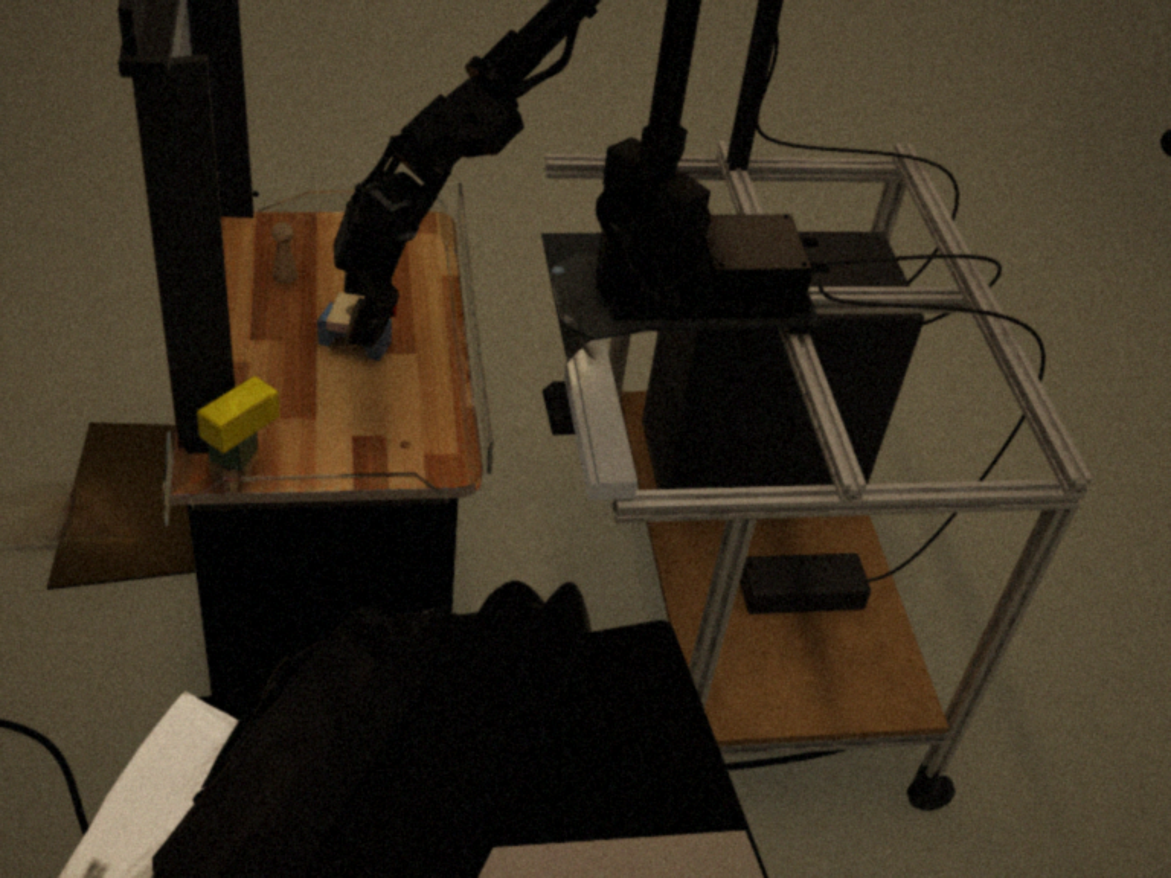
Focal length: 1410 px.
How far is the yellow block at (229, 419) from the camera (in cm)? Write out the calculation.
Physical size ≈ 6.9 cm
Edge pixels: (201, 438), (275, 389)
Apparent size = √((275 − 201)² + (438 − 389)²) = 89 px
Distance from the camera = focal length × physical size / apparent size = 1410 × 6.9 / 89 = 109.3 cm
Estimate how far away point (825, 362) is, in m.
1.55
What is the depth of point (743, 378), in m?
1.55
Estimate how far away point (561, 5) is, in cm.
105.2
